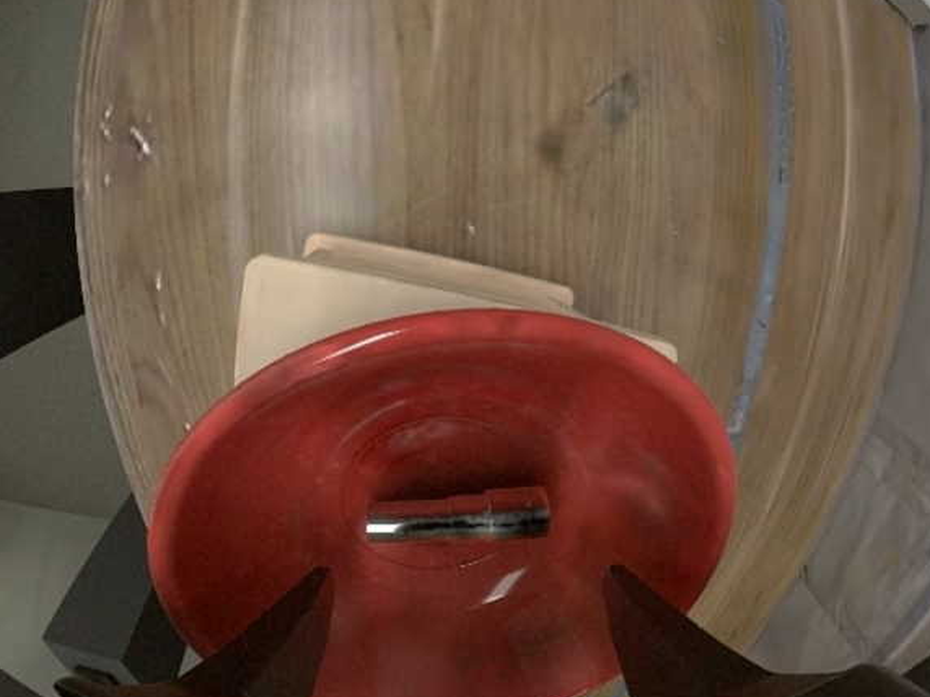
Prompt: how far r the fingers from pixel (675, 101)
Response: 27.7 centimeters

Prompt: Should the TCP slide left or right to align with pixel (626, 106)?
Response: right

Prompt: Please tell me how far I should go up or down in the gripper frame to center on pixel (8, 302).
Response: 6.7 centimeters up

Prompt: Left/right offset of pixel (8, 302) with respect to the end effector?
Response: 39.2 centimeters left

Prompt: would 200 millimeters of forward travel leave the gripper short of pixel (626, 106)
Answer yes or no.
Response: no

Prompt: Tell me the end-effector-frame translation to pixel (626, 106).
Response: 9.5 centimeters right, then 16.9 centimeters up, then 16.1 centimeters forward

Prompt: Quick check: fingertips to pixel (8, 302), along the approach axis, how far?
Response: 16.0 centimeters

